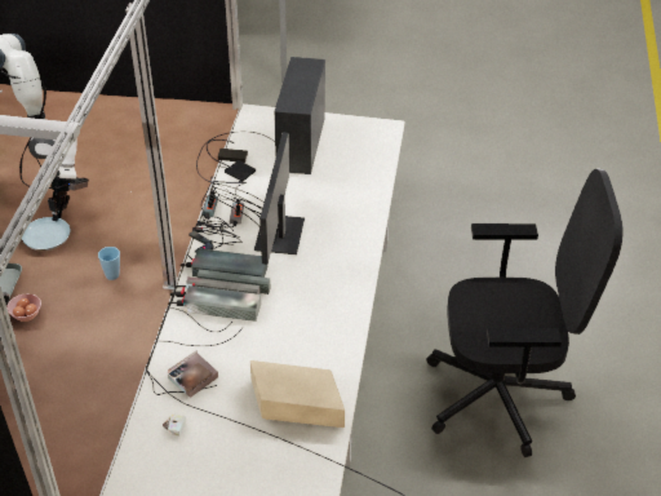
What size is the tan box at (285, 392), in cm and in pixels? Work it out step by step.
Actual size ≈ 28.8 cm
Endpoints: (254, 389), (340, 398)
Apparent size = sqrt((340 - 254)^2 + (398 - 389)^2) = 86 px
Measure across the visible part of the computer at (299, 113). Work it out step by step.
Actual size ≈ 51.6 cm
Endpoints: (299, 56), (299, 174)
Apparent size = 174 - 56 = 118 px
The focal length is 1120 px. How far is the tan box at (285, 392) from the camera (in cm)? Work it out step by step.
Depth = focal length * actual size / apparent size = 1120 * 28.8 / 86 = 375.1 cm
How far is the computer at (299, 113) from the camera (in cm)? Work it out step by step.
Depth = focal length * actual size / apparent size = 1120 * 51.6 / 118 = 489.8 cm
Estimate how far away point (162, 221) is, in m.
3.956
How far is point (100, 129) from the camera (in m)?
4.908
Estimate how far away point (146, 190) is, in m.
4.602
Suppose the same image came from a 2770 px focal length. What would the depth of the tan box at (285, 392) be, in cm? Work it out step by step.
Depth = focal length * actual size / apparent size = 2770 * 28.8 / 86 = 927.6 cm
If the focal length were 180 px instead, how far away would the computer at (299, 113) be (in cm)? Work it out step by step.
Depth = focal length * actual size / apparent size = 180 * 51.6 / 118 = 78.7 cm
